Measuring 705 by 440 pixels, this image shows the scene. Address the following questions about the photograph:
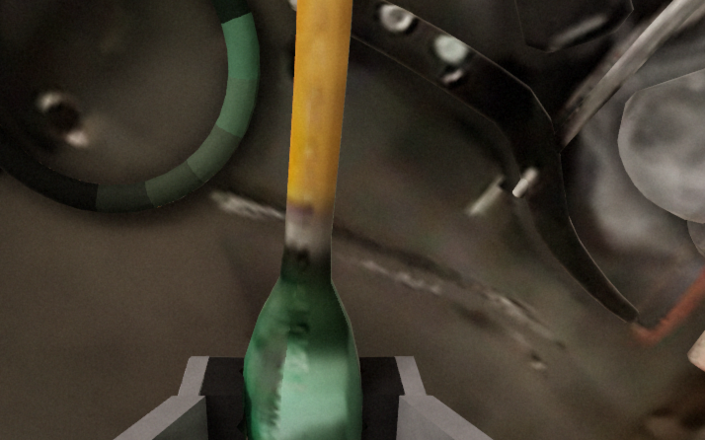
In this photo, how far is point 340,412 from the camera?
0.412ft

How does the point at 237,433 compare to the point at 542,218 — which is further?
the point at 542,218

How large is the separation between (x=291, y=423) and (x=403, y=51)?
101mm

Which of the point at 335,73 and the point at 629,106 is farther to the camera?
the point at 629,106

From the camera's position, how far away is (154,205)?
185mm

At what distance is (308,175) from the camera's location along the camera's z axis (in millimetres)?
110

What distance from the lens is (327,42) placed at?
98 millimetres

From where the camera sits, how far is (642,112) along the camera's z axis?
0.174 m

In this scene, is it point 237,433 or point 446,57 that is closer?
point 237,433

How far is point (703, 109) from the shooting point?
0.162 m

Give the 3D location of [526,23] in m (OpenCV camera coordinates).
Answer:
(0.048, -0.055, 0.159)

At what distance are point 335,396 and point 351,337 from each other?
0.013 m

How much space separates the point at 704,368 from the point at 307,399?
118mm

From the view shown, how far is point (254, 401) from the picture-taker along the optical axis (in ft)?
0.421

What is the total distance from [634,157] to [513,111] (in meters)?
0.052

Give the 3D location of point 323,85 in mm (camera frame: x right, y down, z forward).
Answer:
(-5, -25, 102)

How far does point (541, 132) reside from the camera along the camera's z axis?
16.2cm
